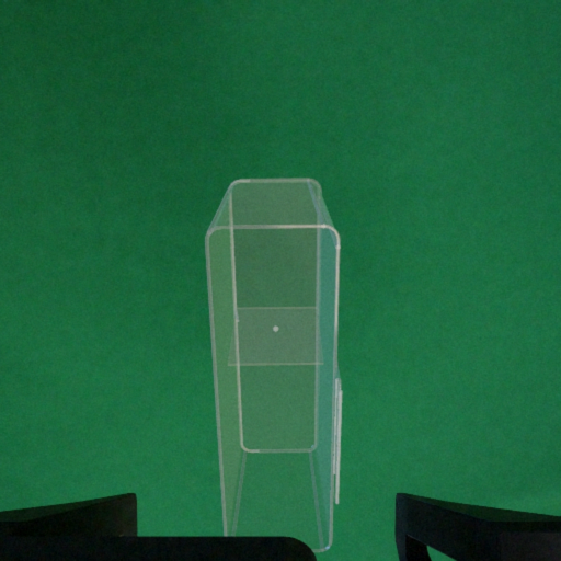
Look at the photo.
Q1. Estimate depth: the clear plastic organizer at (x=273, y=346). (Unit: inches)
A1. 10.0 inches

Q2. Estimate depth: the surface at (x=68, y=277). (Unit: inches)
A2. 11.3 inches

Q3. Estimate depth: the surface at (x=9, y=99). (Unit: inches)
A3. 10.0 inches

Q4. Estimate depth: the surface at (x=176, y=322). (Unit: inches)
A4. 11.6 inches

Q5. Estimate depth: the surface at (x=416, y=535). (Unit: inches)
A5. 6.1 inches

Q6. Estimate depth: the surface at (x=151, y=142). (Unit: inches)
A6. 10.3 inches

